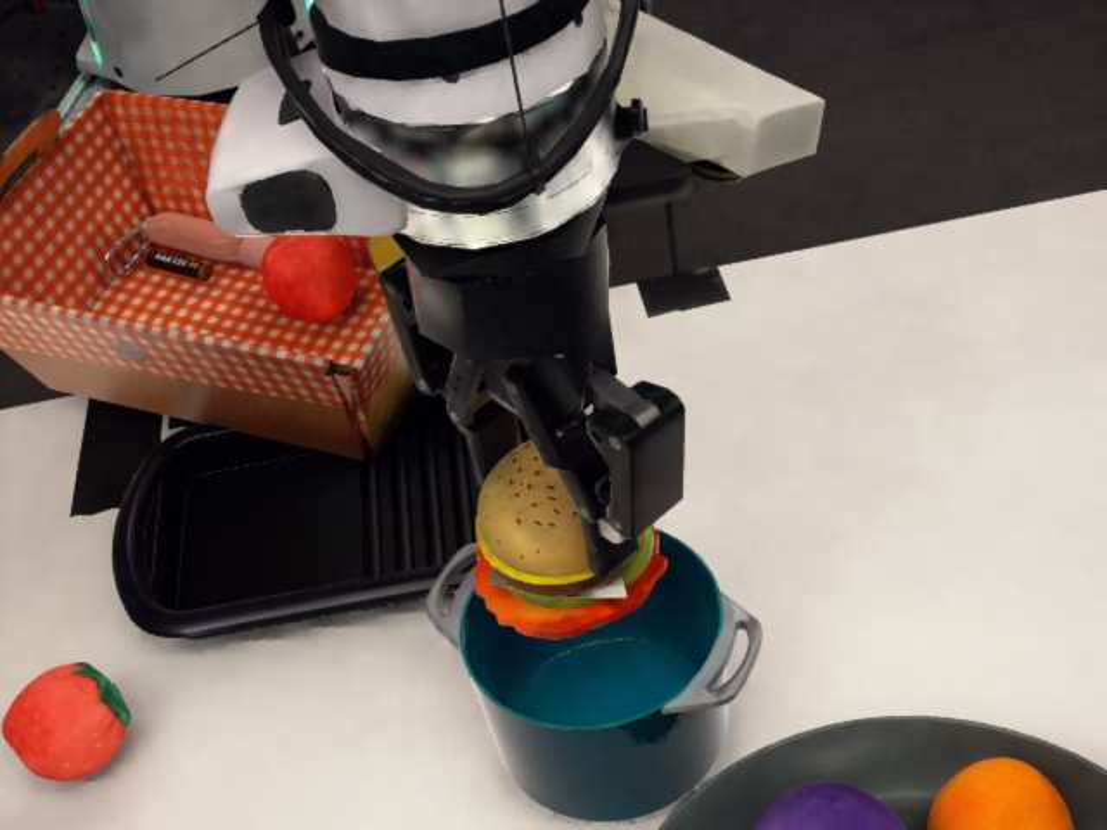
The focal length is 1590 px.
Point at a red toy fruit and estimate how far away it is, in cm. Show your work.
Position in the image: (49, 734)
Opposite edges: (24, 765), (110, 679)
Span in pixels = √((110 - 24)² + (765 - 679)²) = 122 px
Actual span ≈ 5.5 cm
Depth = focal length · actual span / span in pixels = 1590 · 5.5 / 122 = 71.7 cm
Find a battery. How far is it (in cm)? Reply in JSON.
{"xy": [156, 258], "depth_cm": 96.3}
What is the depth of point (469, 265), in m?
0.51
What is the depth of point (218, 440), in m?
0.89
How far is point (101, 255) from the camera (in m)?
0.95
